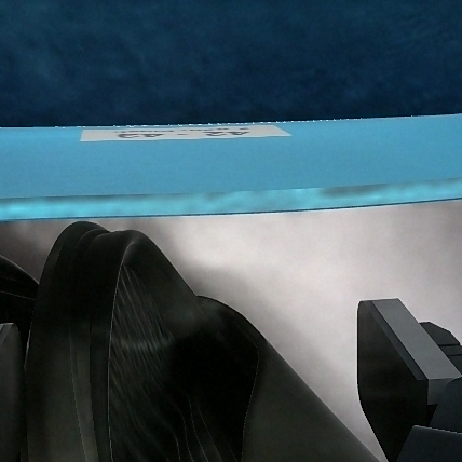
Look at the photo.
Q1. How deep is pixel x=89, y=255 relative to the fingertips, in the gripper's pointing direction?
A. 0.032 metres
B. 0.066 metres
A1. A

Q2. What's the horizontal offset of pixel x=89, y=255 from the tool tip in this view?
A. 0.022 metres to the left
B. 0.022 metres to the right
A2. A

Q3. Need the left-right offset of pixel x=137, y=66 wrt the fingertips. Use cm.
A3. 1.3 centimetres to the left

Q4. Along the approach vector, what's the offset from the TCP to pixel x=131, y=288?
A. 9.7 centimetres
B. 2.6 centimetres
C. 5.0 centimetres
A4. C

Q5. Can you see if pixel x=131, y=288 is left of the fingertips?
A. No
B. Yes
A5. B

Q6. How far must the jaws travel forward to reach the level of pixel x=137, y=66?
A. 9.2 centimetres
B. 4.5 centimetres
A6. A

